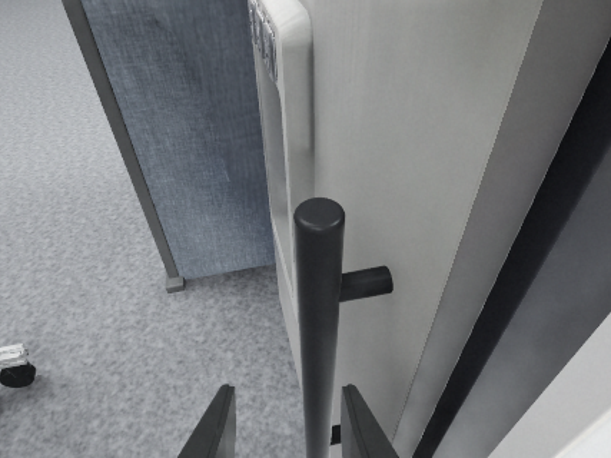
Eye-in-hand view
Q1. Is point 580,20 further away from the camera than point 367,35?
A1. No

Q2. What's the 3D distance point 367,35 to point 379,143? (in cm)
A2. 2.6 cm

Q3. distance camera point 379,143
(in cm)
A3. 10.5 cm

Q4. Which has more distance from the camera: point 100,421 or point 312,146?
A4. Point 100,421

